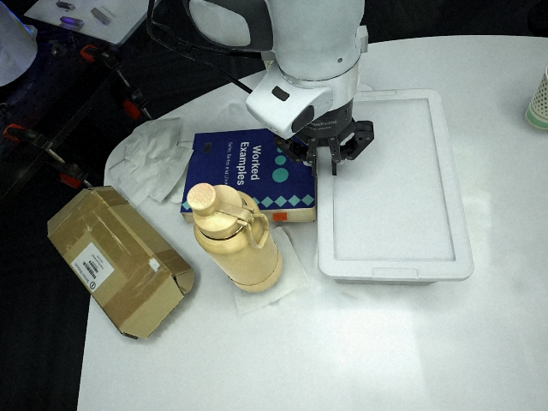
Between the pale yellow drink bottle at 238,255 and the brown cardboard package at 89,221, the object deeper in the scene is the brown cardboard package.
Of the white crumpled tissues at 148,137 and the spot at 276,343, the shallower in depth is the spot at 276,343.
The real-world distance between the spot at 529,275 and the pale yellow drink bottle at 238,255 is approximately 0.460 m.
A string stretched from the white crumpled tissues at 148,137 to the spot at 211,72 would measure 1.229 m.
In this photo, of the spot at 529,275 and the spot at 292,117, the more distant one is the spot at 529,275.
